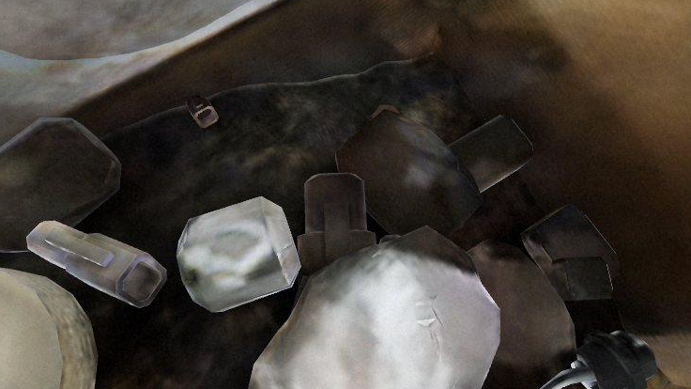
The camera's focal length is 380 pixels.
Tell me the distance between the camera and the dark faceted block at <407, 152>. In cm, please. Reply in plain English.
Measured from the camera, the dark faceted block at <407, 152> is 14.7 centimeters away.
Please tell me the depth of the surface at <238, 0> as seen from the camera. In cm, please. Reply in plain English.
From the viewpoint of this photo, the surface at <238, 0> is 14.6 centimeters away.
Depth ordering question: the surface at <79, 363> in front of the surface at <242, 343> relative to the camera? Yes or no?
Yes
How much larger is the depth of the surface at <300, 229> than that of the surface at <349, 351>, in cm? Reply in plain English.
The depth offset of the surface at <300, 229> relative to the surface at <349, 351> is 6.2 centimeters.
